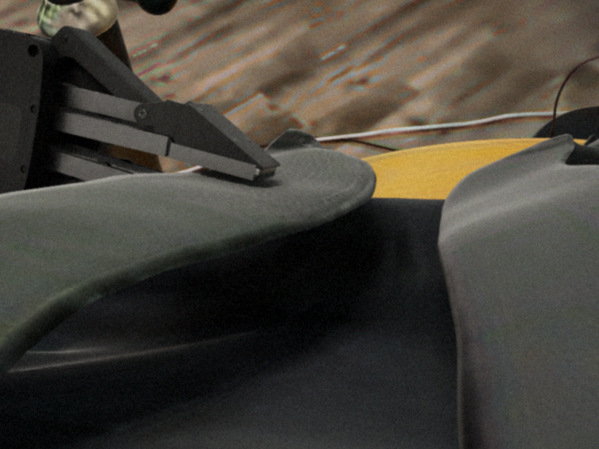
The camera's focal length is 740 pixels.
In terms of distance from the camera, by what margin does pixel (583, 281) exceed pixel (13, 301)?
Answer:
21 millimetres, approximately.
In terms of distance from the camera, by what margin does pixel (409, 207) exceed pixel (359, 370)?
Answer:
215 millimetres, approximately.
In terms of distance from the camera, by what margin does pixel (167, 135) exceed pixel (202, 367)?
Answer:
81 millimetres, approximately.
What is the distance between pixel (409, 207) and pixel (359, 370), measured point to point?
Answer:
228 millimetres or so.
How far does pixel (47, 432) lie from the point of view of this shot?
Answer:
Depth: 125 millimetres.
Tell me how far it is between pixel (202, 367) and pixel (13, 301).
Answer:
Roughly 108 millimetres in a straight line.
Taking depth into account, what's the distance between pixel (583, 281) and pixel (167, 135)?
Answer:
Close to 198 millimetres.
